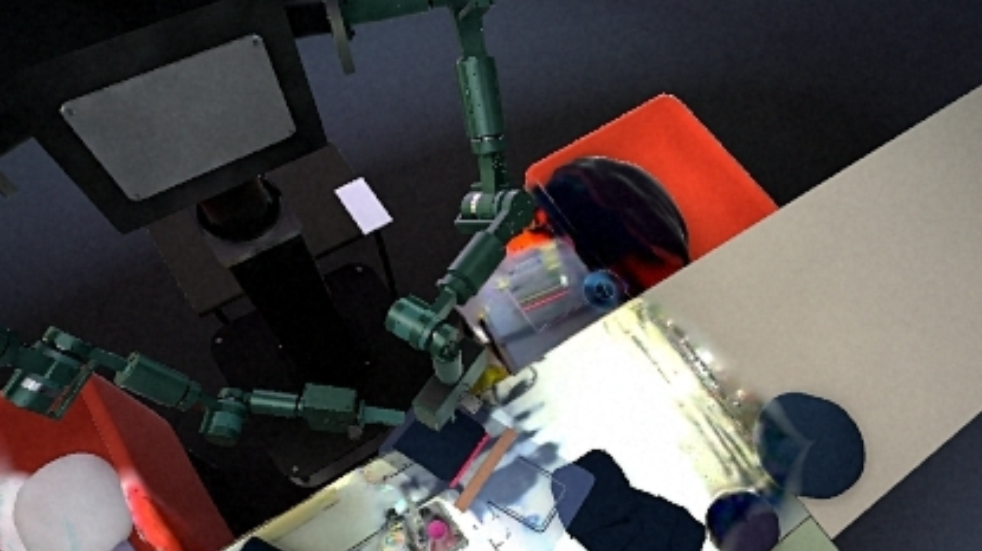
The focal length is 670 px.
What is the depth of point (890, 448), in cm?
140.3
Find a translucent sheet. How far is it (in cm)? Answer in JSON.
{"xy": [526, 488], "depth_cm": 126.3}
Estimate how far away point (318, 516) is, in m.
1.22
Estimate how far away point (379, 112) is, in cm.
253.8
